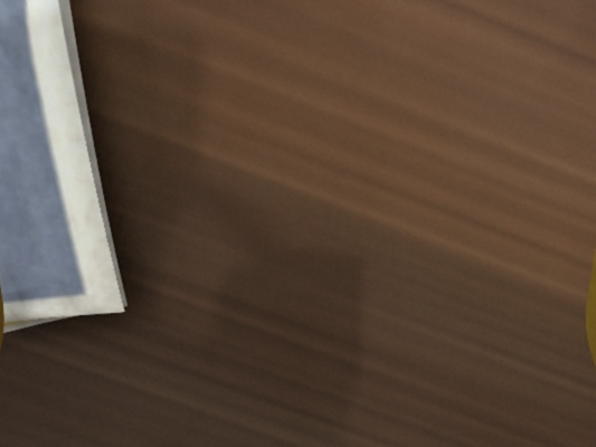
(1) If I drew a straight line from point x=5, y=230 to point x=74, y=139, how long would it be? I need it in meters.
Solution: Just about 0.030 meters.
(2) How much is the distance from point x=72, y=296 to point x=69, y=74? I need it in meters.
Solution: About 0.057 meters.
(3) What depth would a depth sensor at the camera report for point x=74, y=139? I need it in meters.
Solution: Around 0.199 meters.
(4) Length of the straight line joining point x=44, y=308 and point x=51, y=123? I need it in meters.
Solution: 0.050 meters or so.
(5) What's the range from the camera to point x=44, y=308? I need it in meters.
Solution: 0.215 meters or so.
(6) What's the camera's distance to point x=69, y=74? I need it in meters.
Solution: Its depth is about 0.195 meters.
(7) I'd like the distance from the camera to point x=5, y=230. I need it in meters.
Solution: Its depth is about 0.206 meters.
